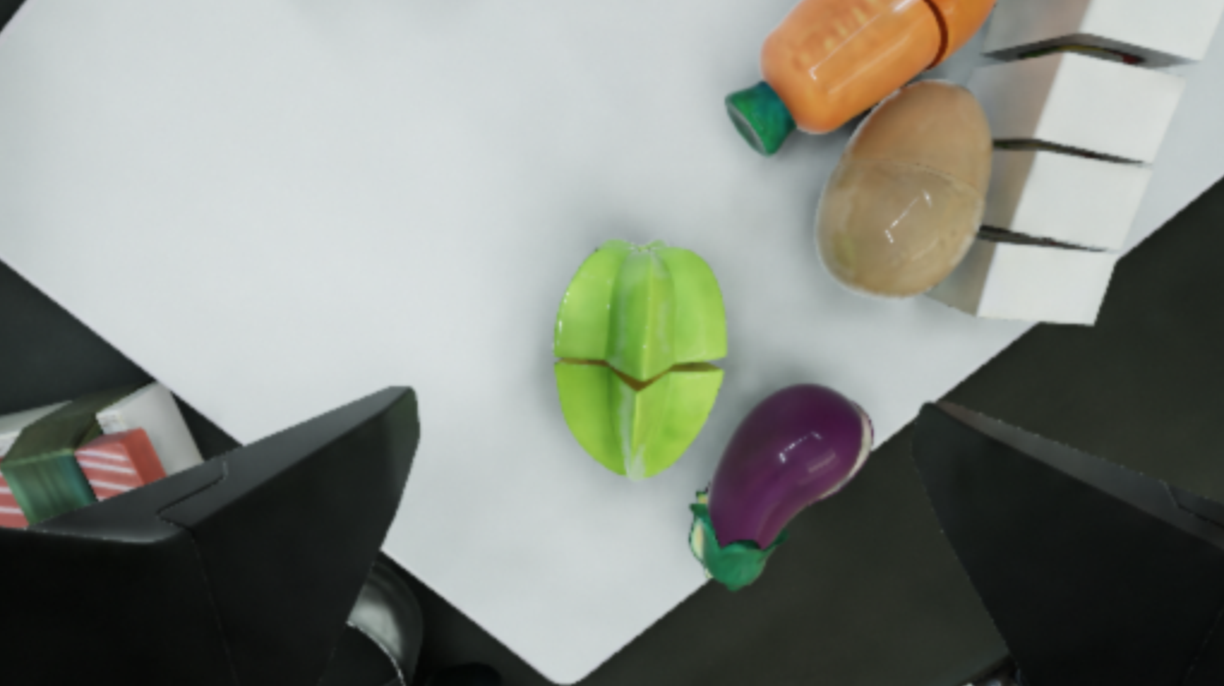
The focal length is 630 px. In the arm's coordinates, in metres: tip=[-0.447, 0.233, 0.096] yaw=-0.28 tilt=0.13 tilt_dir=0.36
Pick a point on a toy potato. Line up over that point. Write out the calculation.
Toy potato: pixel (891, 207)
Going straight down, the gripper lands at: (625, 328)
Gap right in the image ≈ 0.067 m
Gap up in the image ≈ 0.032 m
Image right, in the arm's axes = (cos(yaw), sin(yaw)) = (cos(-0.28), sin(-0.28)) = (0.961, -0.276)
Image up, in the arm's axes = (-sin(yaw), cos(yaw)) = (0.276, 0.961)
Move = gap right × image right + gap up × image up = 0.067 × (0.961, -0.276) + 0.032 × (0.276, 0.961) = (0.073, 0.012) m
New position = tip + move = (-0.447, 0.233) + (0.073, 0.012) = (-0.374, 0.245) m
Distance to move = √(0.073² + 0.012²) = 0.074 m
Lined up before the move (within 0.02 m)? 0.074 ≥ 0.02, so no
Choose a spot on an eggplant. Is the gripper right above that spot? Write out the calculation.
Eggplant: pixel (778, 456)
Going straight down, the gripper lands at: (625, 328)
Gap right in the image ≈ 0.049 m
Gap up in the image ≈ -0.043 m
Image right, in the arm's axes = (cos(yaw), sin(yaw)) = (cos(-0.28), sin(-0.28)) = (0.961, -0.276)
Image up, in the arm's axes = (-sin(yaw), cos(yaw)) = (0.276, 0.961)
Move = gap right × image right + gap up × image up = 0.049 × (0.961, -0.276) + (-0.043) × (0.276, 0.961) = (0.035, -0.055) m
New position = tip + move = (-0.447, 0.233) + (0.035, -0.055) = (-0.412, 0.178) m
Distance to move = √(0.035² + (-0.055)²) = 0.065 m
Lined up (within 0.02 m)? 0.065 ≥ 0.02, so no
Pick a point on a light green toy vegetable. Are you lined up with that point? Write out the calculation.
Light green toy vegetable: pixel (646, 291)
Going straight down, the gripper lands at: (625, 328)
Gap right in the image ≈ 0.005 m
Gap up in the image ≈ 0.010 m
Image right, in the arm's axes = (cos(yaw), sin(yaw)) = (cos(-0.28), sin(-0.28)) = (0.961, -0.276)
Image up, in the arm's axes = (-sin(yaw), cos(yaw)) = (0.276, 0.961)
Move = gap right × image right + gap up × image up = 0.005 × (0.961, -0.276) + 0.010 × (0.276, 0.961) = (0.008, 0.008) m
New position = tip + move = (-0.447, 0.233) + (0.008, 0.008) = (-0.439, 0.241) m
Distance to move = √(0.008² + 0.008²) = 0.011 m
Lined up (within 0.02 m)? 0.011 < 0.02, so yes
